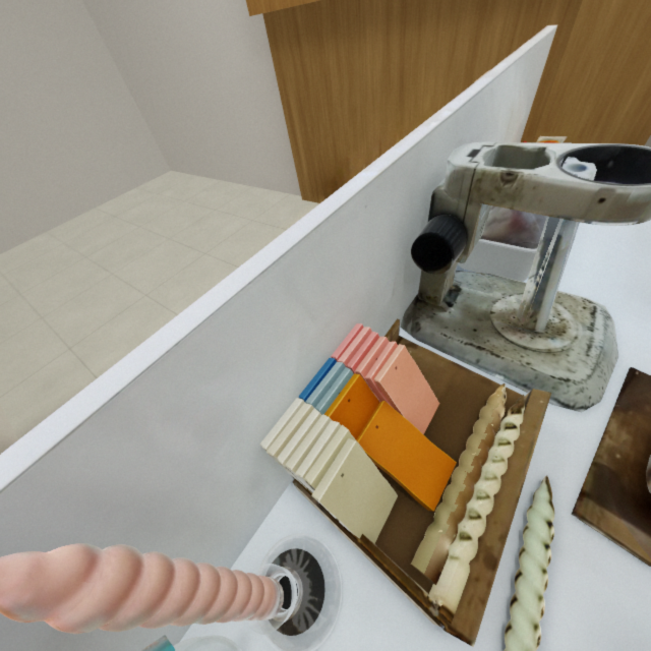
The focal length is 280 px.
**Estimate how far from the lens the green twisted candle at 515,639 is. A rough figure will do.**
About 8 inches

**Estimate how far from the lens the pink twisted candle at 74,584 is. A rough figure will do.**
About 3 inches

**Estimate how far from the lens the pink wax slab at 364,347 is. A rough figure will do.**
About 11 inches

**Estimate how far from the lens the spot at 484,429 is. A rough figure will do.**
About 11 inches

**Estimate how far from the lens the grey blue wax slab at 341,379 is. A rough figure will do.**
About 10 inches

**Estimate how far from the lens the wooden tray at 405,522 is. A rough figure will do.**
About 10 inches

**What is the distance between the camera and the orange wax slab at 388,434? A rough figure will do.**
About 10 inches

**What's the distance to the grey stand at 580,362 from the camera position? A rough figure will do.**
About 13 inches

